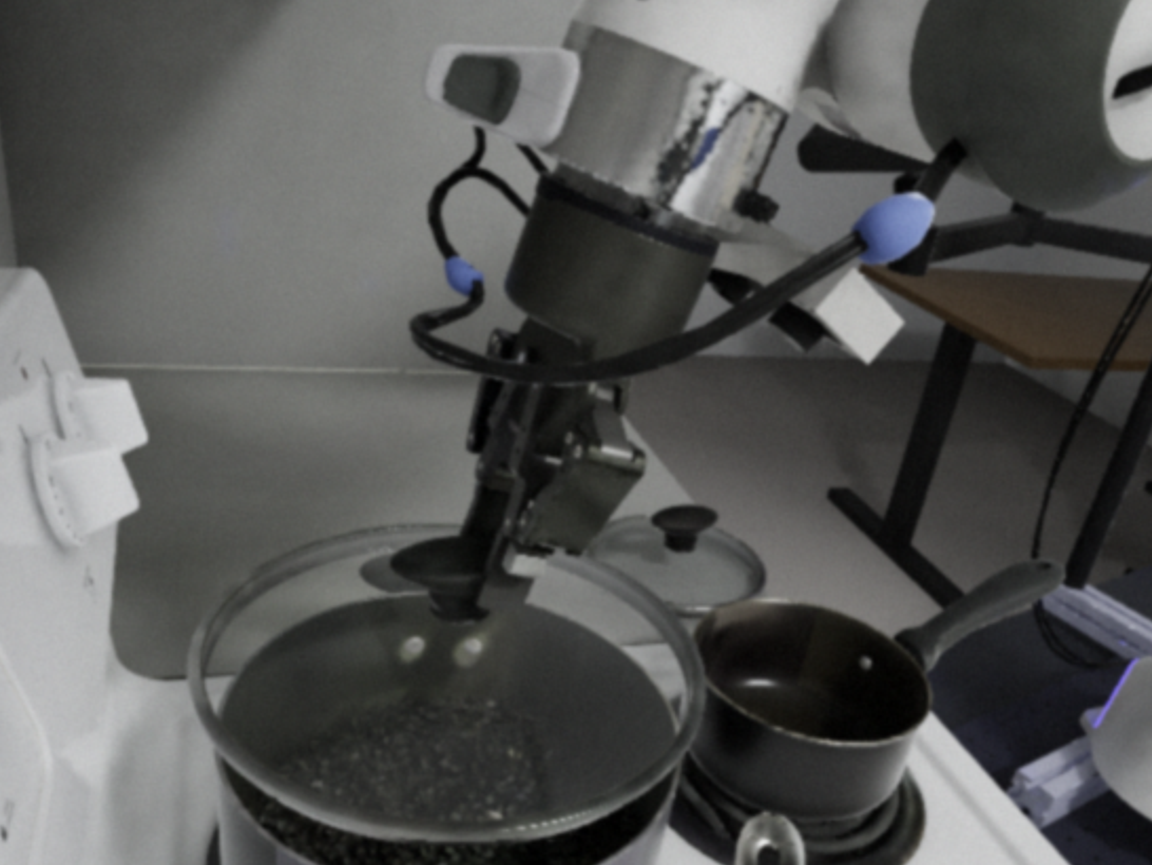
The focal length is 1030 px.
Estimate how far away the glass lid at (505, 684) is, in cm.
44.3
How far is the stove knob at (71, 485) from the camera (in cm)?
41.9
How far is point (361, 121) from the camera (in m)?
1.057
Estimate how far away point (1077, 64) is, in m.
0.298
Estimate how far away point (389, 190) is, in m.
1.099
